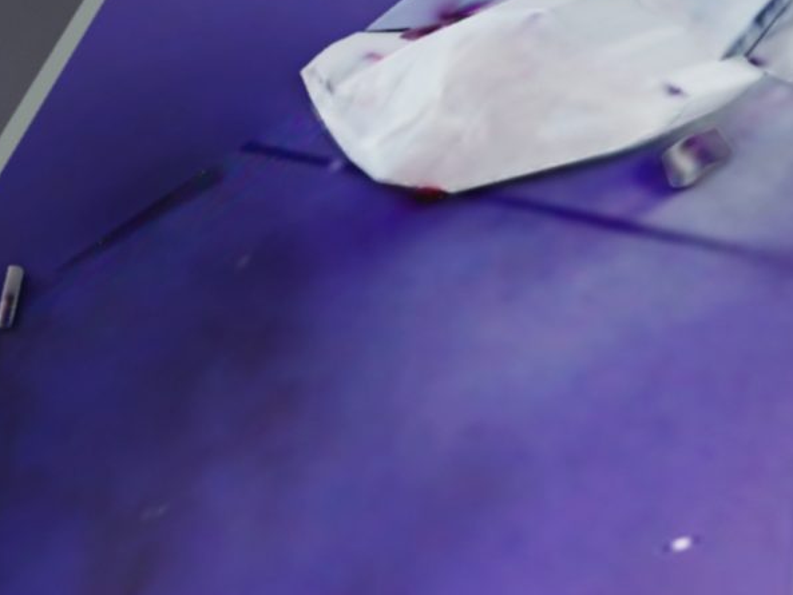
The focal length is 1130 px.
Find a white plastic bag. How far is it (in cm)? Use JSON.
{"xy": [482, 79], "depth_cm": 103.9}
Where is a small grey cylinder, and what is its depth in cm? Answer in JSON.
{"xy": [8, 309], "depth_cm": 95.4}
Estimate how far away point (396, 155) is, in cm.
105.0
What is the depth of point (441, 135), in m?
1.044
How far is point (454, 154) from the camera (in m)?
1.045
